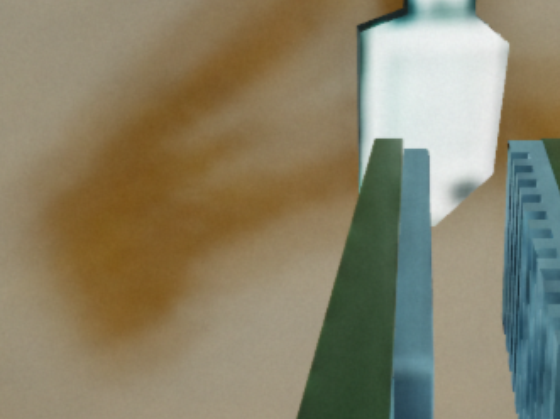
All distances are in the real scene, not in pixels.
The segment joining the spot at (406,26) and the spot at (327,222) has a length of 8.4 centimetres.
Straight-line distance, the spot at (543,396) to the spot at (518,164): 3.2 centimetres.
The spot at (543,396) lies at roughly 7.8 centimetres from the camera.
